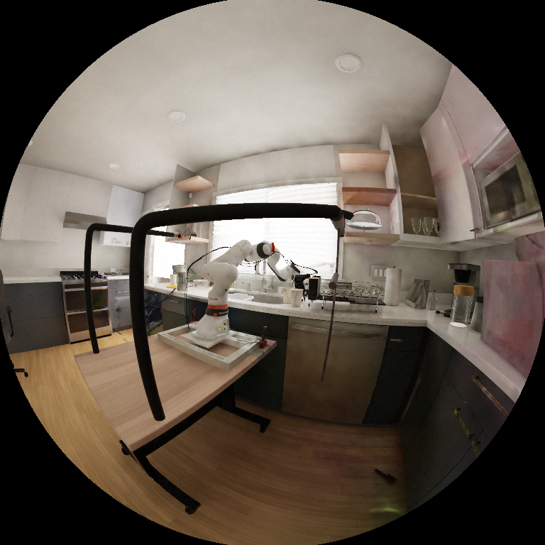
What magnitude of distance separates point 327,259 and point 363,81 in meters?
1.50

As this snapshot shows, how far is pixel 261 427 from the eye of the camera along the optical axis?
1.00m

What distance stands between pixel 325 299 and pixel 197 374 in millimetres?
822

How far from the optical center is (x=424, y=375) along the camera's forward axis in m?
0.72

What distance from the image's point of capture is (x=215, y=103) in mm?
1032

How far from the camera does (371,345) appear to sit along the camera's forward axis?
93.0 centimetres

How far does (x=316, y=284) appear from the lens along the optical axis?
1140 mm

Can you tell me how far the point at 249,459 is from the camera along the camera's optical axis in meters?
0.75

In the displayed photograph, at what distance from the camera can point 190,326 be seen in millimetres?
1085

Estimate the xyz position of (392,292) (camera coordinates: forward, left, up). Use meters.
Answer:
(1.228, -0.903, -0.152)

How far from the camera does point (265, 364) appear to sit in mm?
1195

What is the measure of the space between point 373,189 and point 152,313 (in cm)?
231.1

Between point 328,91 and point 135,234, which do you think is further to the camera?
point 328,91

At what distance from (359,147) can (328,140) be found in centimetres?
32.4

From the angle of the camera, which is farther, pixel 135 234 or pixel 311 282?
pixel 311 282

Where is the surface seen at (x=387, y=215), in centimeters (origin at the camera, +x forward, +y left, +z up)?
(141.8, -102.0, 50.5)

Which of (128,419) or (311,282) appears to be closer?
(128,419)
